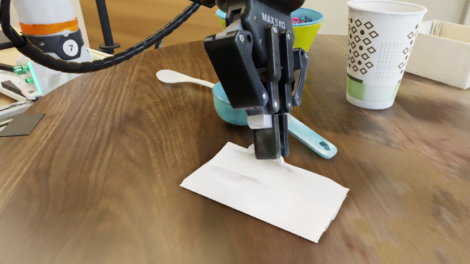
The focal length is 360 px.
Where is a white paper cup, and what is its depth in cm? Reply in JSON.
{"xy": [381, 51], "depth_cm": 39.2}
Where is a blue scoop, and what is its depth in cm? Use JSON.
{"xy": [292, 128], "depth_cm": 34.6}
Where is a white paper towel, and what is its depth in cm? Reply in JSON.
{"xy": [304, 209], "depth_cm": 26.4}
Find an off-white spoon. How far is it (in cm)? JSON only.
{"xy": [173, 76], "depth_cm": 49.3}
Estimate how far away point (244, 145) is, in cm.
34.9
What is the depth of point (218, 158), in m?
0.314
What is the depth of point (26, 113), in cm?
38.7
